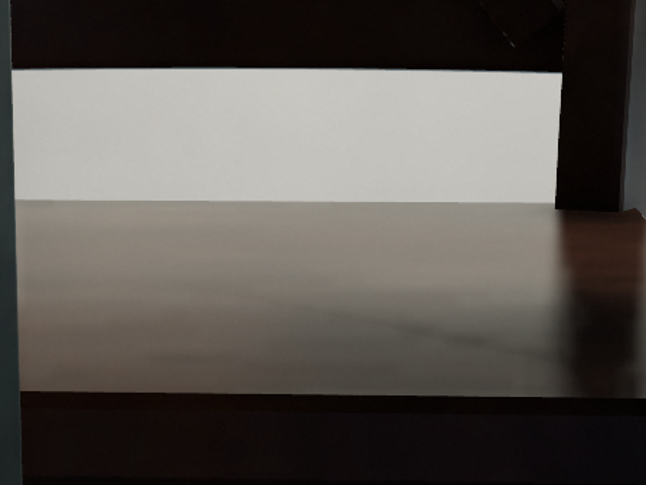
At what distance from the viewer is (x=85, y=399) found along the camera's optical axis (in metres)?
0.776

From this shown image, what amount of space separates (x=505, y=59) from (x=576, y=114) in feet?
0.170

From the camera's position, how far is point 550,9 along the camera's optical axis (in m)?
1.173

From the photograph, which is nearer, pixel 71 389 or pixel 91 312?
pixel 71 389

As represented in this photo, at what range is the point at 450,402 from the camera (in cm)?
76.7

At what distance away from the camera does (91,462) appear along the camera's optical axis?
0.776m

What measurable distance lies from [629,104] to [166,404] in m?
0.428

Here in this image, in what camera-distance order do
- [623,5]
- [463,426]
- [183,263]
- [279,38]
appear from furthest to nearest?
1. [279,38]
2. [623,5]
3. [183,263]
4. [463,426]

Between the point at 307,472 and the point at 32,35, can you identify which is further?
the point at 32,35

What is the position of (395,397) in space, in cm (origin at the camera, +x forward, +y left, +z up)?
(76.9, -1.9, -4.1)

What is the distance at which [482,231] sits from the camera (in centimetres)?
110.3

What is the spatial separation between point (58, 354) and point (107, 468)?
0.228 ft

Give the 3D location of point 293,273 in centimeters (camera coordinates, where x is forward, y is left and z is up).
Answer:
(99.6, 1.0, -1.1)

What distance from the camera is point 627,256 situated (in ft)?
3.391

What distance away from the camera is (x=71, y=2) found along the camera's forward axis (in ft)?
4.024

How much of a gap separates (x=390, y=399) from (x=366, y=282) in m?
0.207

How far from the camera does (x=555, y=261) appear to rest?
1020 mm

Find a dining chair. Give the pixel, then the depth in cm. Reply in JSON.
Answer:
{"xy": [554, 410], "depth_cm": 76.3}
